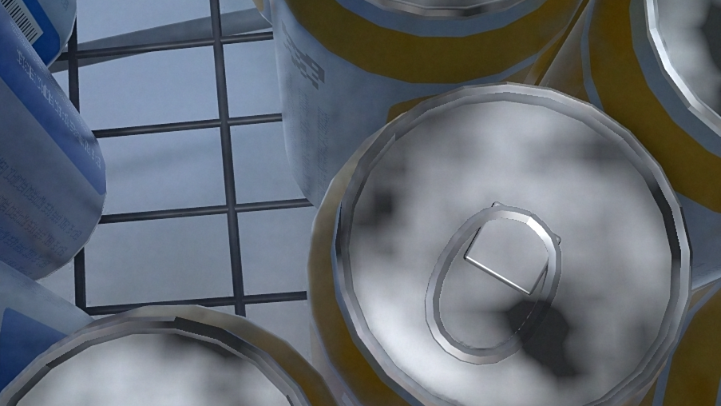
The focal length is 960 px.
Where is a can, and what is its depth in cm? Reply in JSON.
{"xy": [429, 247], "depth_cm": 15.1}
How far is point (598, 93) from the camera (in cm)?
17.6
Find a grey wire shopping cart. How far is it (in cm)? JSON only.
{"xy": [154, 40], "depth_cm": 64.6}
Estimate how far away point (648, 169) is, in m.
0.15
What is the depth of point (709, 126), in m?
0.16
